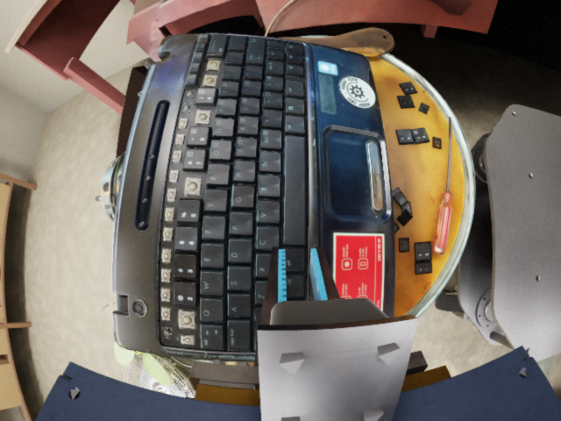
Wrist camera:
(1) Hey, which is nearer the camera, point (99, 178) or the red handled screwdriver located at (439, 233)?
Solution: the red handled screwdriver located at (439, 233)
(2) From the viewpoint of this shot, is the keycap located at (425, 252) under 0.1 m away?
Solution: nope
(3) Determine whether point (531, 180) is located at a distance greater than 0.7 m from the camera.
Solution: nope
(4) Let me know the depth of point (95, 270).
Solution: 1.013 m
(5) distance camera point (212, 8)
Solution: 0.921 m
